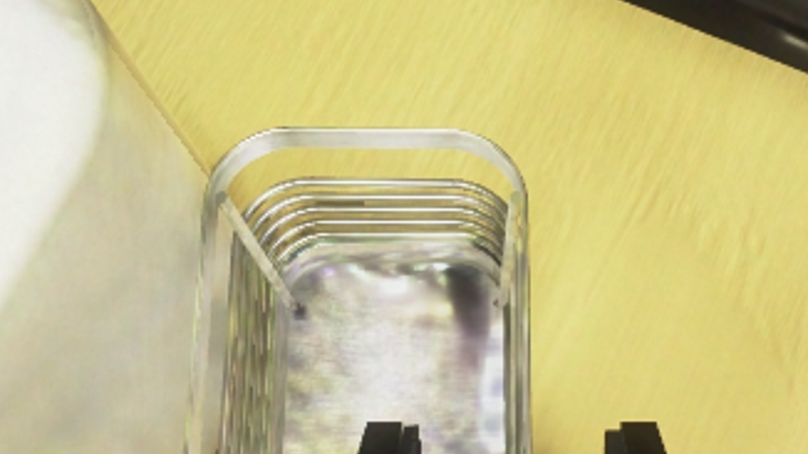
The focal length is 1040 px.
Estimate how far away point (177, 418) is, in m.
0.28
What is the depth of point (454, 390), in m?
0.33
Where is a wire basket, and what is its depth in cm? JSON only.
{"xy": [278, 437], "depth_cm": 32.2}
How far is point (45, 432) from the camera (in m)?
0.21
